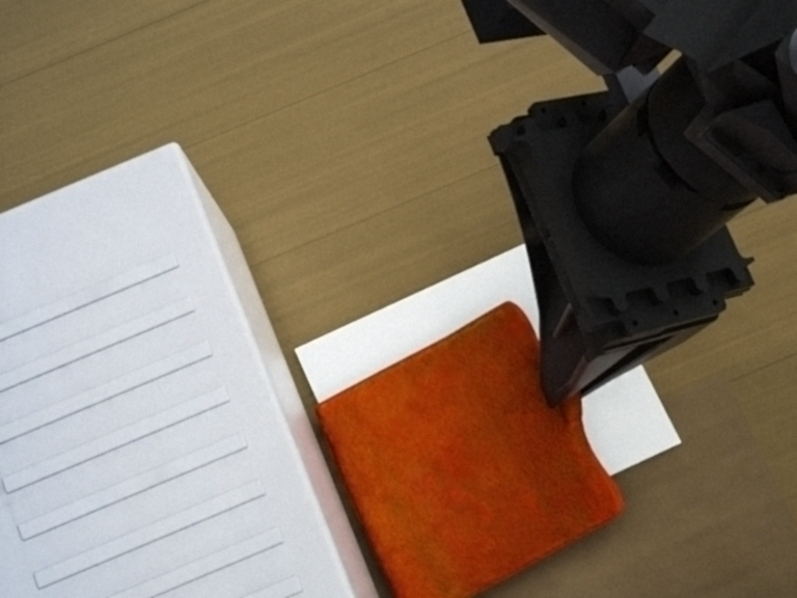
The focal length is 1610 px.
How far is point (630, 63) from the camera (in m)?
0.534
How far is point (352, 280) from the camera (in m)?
0.751
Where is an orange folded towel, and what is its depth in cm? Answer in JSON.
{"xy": [464, 462], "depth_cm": 70.4}
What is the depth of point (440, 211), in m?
0.756
